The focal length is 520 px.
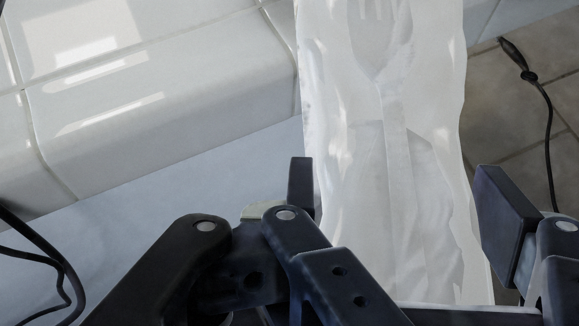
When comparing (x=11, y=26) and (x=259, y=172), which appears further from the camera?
(x=259, y=172)

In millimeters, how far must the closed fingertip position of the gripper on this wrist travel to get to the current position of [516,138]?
1324

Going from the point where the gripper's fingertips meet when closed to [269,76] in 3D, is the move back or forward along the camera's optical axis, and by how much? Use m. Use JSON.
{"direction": "forward", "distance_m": 0.141}

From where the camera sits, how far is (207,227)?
11.8cm

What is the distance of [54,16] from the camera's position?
0.33 meters

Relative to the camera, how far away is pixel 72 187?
319 mm

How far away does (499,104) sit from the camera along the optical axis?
1.41 meters

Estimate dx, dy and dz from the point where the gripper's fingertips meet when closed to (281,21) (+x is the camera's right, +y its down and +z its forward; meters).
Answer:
(-0.038, -0.098, 0.161)

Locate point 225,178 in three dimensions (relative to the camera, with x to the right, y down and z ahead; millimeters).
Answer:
(-54, 13, 443)

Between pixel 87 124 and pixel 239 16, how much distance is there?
0.12m

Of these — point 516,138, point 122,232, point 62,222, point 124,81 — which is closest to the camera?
point 124,81

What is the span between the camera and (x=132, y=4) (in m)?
0.34

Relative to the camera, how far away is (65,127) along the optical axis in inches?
11.45

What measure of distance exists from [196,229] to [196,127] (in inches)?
8.35

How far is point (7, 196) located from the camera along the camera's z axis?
0.30 m

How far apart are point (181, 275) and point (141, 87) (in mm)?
224

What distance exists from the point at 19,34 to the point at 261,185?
0.24 m

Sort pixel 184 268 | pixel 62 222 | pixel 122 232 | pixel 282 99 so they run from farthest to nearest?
pixel 122 232 > pixel 62 222 > pixel 282 99 > pixel 184 268

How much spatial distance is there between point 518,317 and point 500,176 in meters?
0.07

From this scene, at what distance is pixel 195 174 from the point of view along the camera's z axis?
413 mm

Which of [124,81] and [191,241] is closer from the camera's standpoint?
[191,241]

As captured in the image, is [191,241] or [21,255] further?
[21,255]

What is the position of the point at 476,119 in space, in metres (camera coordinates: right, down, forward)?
(0.498, -0.116, 1.392)

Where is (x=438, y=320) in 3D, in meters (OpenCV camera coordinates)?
(0.027, 0.029, 0.095)

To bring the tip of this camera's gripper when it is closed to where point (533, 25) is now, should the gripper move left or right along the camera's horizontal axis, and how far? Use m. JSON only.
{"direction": "right", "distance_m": 0.684}

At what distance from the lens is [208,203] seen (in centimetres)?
47.2

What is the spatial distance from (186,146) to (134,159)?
0.112ft
